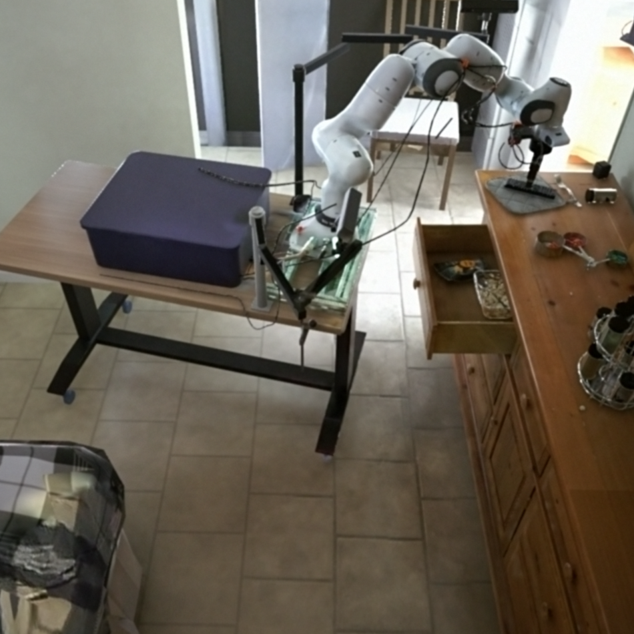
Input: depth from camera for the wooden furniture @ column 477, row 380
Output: 2.5 m
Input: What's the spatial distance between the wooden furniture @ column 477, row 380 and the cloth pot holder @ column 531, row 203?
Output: 0.7 m
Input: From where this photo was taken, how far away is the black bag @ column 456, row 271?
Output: 2.3 m
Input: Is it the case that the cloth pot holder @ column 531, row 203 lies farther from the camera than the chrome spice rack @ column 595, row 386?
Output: yes
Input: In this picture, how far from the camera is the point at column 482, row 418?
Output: 2.4 m
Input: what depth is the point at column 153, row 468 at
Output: 2.5 m
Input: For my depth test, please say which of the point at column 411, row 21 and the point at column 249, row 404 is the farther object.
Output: the point at column 411, row 21
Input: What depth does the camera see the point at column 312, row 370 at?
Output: 2.7 m
